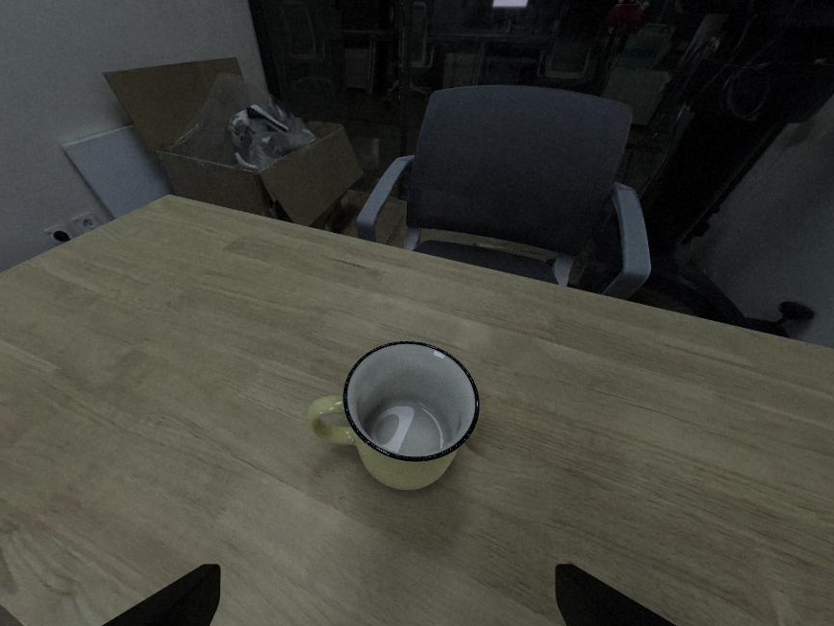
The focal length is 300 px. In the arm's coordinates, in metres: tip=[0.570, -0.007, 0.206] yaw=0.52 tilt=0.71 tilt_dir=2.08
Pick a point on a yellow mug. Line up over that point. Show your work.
Yellow mug: pixel (388, 420)
Where the gripper would land: (385, 602)
Offset right in the picture ≈ 0.004 m
Offset up in the picture ≈ 0.126 m
Picture right, in the arm's axes = (cos(yaw), sin(yaw)) = (cos(0.52), sin(0.52)) = (0.868, 0.497)
Picture up, in the arm's axes = (-sin(yaw), cos(yaw)) = (-0.497, 0.868)
Move = offset right × picture right + offset up × picture up = 0.004 × (0.868, 0.497) + 0.126 × (-0.497, 0.868) = (-0.059, 0.111) m
Goal = tip + move = (0.570, -0.007) + (-0.059, 0.111) = (0.511, 0.104) m
Distance to move = √((-0.059)² + 0.111²) = 0.126 m
Lined up before moving (within 0.02 m)? 0.126 ≥ 0.02, so no
